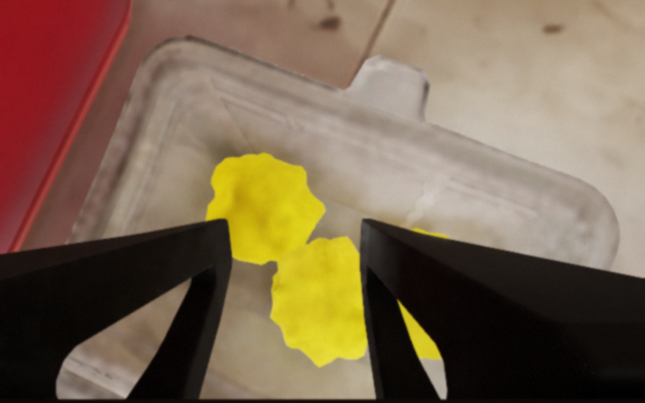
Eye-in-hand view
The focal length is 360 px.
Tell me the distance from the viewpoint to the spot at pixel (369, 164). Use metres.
Estimated at 0.123 metres.
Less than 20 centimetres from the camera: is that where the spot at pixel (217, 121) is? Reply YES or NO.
YES
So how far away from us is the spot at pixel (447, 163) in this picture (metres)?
Close to 0.114 metres.
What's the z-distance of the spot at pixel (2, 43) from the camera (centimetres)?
Its depth is about 10.6 centimetres.
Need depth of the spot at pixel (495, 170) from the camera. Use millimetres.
Its depth is about 112 millimetres.
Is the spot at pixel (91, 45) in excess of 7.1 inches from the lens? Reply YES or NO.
NO
